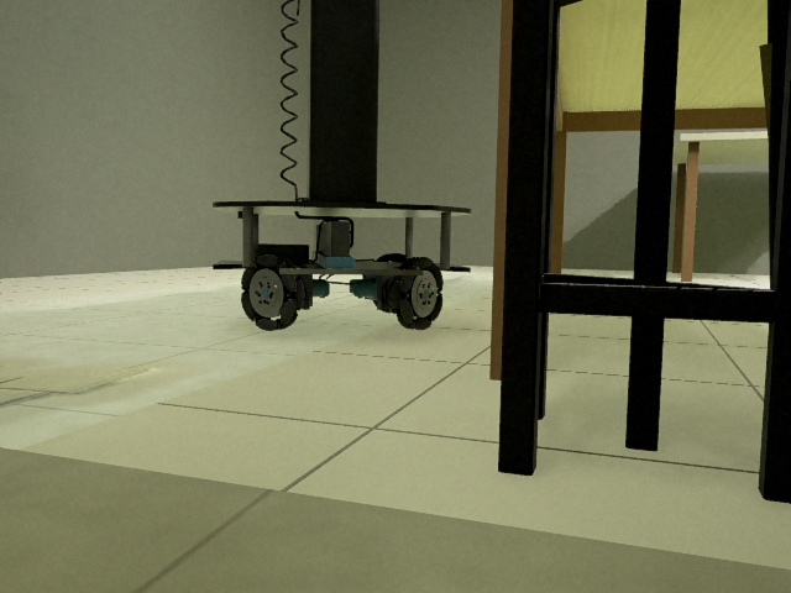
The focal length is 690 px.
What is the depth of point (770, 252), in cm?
61.2
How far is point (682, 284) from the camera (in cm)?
62.9
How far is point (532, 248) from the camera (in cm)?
57.9
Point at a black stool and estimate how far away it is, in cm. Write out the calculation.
Position in the image: (650, 273)
Edges: (644, 42), (644, 450)
Size in the image = 450 − 42 = 408 px
True size ≈ 39.0 cm
Distance = focal length × true size ÷ size in the image = 690 × 39.0 ÷ 408 = 66.0 cm
